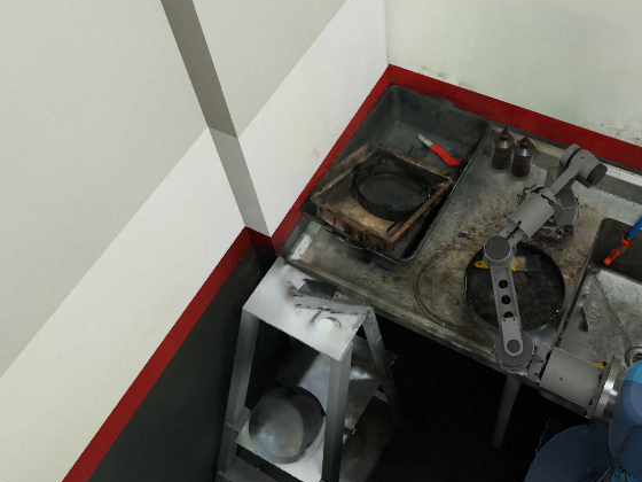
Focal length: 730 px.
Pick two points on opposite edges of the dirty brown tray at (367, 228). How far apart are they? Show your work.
Real size ≈ 26.6 cm
Edge pixels: (352, 167), (414, 227)
Size in pixels = √((414 − 352)² + (227 − 167)²) = 86 px
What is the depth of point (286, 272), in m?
2.030
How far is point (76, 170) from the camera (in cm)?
133.8
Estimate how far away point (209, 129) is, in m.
1.692
